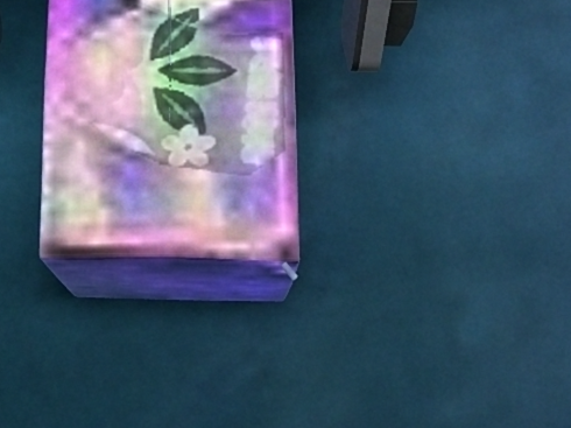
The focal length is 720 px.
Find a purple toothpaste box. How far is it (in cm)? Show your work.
Location: (166, 71)
Endpoints: (43, 130), (295, 130)
Size in the image = 295 - 43 = 252 px
Real size ≈ 5.4 cm
Distance = focal length · real size / size in the image = 720 · 5.4 / 252 = 15.4 cm
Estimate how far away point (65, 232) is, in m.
0.149
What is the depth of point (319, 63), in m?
0.203
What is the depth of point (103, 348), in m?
0.185
